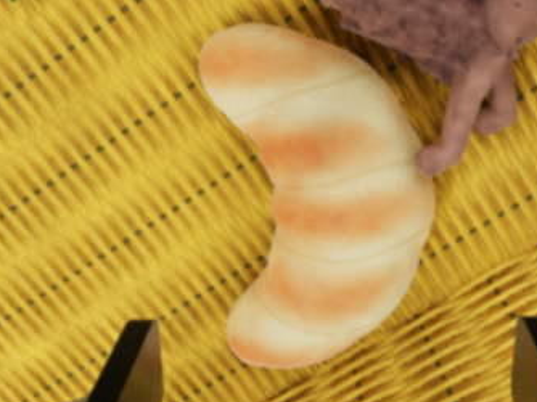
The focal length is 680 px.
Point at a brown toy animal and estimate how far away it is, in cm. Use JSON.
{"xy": [492, 20], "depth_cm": 19.4}
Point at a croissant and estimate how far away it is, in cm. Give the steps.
Location: (356, 269)
Opposite edges: (306, 35), (340, 353)
Size in pixels = √((340 − 306)² + (353 − 35)²) = 320 px
Physical size ≈ 10.9 cm
Distance from the camera = focal length × physical size ÷ size in pixels = 680 × 10.9 ÷ 320 = 23.2 cm
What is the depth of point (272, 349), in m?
0.238
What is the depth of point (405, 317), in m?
0.265
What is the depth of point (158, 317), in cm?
26.6
